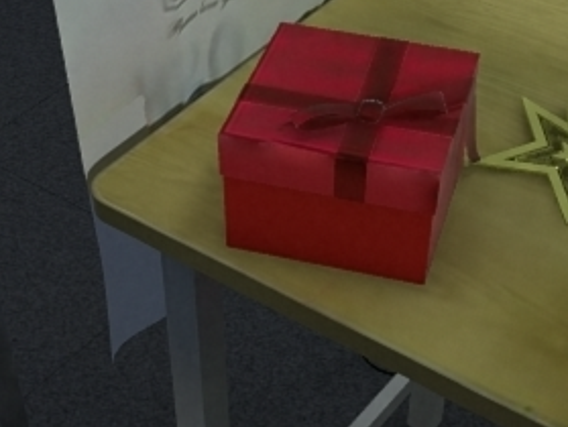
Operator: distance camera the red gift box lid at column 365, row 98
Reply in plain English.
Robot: It's 88 cm away.
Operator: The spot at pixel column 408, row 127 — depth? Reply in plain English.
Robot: The spot at pixel column 408, row 127 sits about 85 cm away.
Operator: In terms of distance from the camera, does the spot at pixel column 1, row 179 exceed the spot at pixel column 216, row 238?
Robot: Yes
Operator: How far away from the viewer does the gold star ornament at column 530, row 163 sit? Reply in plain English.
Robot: Maybe 98 cm.
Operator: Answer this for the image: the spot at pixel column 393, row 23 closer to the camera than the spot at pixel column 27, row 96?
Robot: Yes
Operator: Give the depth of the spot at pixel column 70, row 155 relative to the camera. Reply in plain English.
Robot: Somewhere near 221 cm.
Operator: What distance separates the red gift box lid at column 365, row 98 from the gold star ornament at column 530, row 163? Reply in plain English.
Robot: Estimated: 17 cm.
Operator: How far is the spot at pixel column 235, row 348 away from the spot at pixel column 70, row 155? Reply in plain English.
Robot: Estimated: 57 cm.
